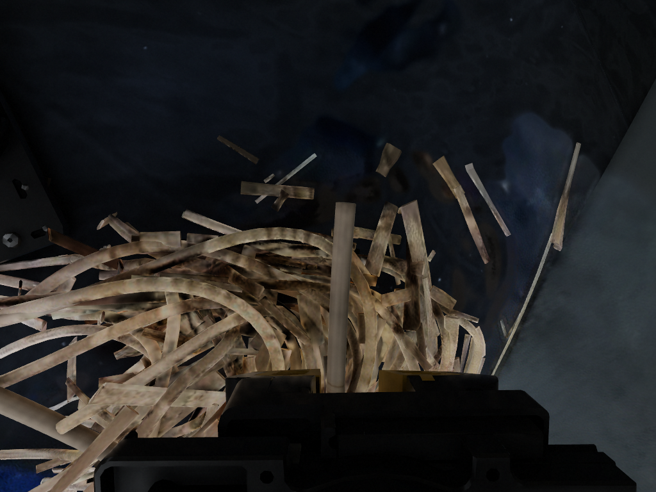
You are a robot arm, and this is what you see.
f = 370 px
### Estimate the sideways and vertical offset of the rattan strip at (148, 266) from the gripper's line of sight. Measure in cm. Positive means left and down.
[10.0, -5.1]

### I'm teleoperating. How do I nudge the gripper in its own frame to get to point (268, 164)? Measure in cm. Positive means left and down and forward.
[6.4, -12.6, 18.1]

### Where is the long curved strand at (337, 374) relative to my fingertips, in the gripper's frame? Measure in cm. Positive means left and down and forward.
[0.4, 1.2, 4.3]

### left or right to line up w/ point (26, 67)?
left

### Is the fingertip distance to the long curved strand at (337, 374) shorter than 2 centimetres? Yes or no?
No

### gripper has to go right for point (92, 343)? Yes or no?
No

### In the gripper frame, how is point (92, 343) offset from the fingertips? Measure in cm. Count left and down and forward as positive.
[13.3, -1.0, 3.0]

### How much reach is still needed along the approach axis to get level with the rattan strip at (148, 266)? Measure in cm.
2.6

